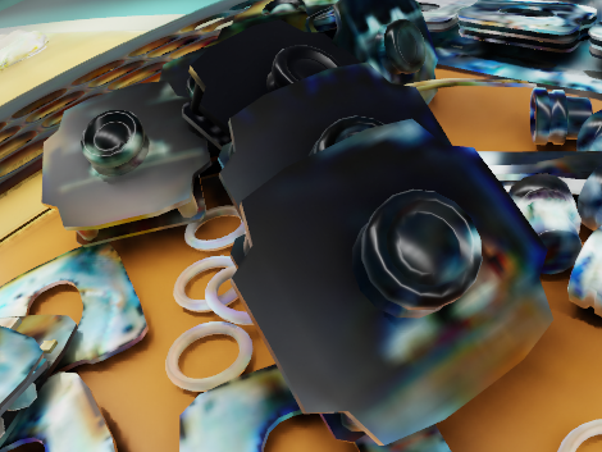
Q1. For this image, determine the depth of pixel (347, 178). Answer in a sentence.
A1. As far as I can tell, pixel (347, 178) is 8.8 centimeters from the camera.

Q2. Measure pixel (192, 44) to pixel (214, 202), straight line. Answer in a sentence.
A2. Between pixel (192, 44) and pixel (214, 202), the distance is 17.1 centimeters.

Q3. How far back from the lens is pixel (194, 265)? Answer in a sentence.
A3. The camera sees pixel (194, 265) at a depth of 13.8 centimeters.

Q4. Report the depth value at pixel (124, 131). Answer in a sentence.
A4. Relative to the camera, pixel (124, 131) sits at a depth of 14.3 centimeters.

